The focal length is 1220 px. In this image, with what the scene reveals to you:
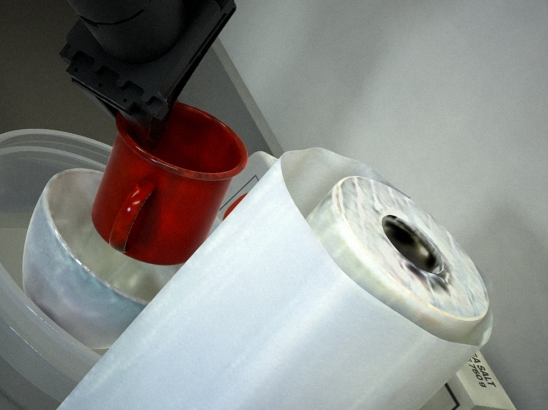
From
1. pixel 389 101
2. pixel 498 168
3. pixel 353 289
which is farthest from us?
pixel 389 101

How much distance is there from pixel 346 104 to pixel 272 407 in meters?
0.488

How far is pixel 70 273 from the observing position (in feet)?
2.556

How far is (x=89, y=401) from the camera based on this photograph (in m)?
0.680

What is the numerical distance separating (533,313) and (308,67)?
1.116 feet

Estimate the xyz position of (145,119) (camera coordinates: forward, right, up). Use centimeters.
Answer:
(75.1, -8.0, 5.3)

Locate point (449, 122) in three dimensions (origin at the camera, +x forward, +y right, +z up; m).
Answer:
(0.965, 0.139, 0.066)

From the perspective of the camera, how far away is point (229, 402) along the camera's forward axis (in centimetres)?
61.2

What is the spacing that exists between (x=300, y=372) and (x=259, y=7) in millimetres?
631

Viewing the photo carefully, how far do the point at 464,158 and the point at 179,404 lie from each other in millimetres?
398

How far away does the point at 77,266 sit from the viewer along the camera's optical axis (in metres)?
0.775

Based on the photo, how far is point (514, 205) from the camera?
90.3 cm

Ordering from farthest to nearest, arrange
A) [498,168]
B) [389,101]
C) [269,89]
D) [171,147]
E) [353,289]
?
[269,89]
[389,101]
[498,168]
[171,147]
[353,289]

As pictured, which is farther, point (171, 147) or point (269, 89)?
point (269, 89)

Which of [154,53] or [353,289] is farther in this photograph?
[154,53]

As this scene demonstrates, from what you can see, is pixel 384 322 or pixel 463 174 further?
pixel 463 174

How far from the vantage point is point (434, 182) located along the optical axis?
96.3cm

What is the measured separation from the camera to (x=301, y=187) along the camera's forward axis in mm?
680

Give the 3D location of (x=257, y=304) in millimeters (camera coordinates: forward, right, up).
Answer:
(600, -8, -49)

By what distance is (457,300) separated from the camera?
0.626 metres

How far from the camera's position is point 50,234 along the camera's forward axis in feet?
2.574

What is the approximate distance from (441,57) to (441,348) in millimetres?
441

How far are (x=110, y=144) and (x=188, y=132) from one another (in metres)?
0.287
